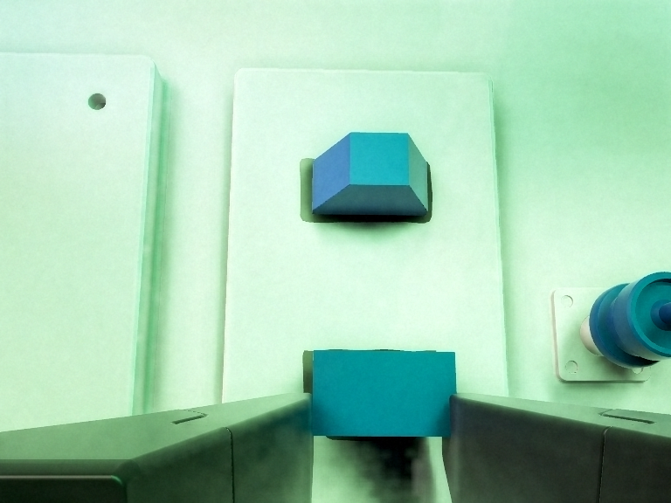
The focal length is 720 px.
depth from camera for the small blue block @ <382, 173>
11.7cm
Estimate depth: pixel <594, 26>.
15.3cm
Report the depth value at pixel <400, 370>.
10.4cm
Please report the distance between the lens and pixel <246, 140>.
13.5cm
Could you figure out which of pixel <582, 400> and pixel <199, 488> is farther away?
Pixel <582, 400>
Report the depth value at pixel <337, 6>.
15.1cm
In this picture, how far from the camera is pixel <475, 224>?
13.2cm
